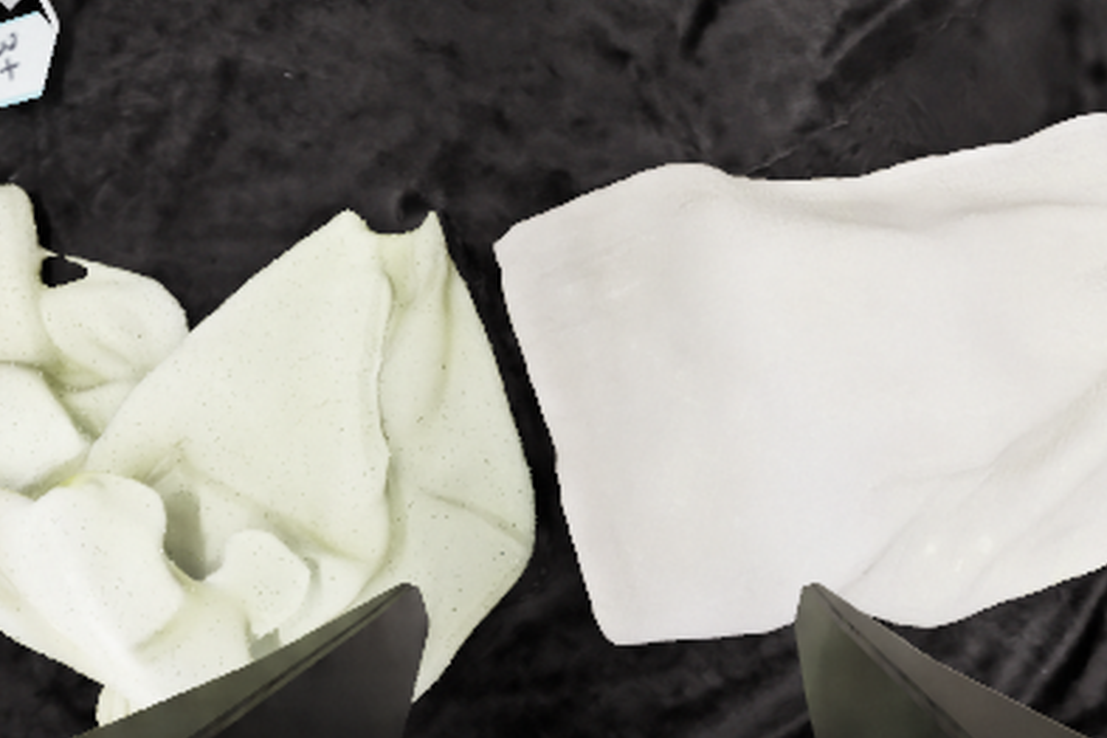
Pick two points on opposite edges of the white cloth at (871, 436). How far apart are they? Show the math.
Real size ~ 17.5 cm
Edges: (841, 180), (893, 622)
Size in pixels = sqrt((893 - 841)**2 + (622 - 180)**2) = 445 px
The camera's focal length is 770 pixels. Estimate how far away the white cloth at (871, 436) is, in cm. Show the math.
Depth = focal length * real size / size in pixels = 770 * 17.5 / 445 = 30.3 cm
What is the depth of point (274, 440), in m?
0.289
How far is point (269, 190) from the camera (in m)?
0.316
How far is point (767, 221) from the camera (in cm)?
29.2
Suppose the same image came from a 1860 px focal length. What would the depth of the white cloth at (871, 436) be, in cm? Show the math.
Depth = focal length * real size / size in pixels = 1860 * 17.5 / 445 = 73.1 cm
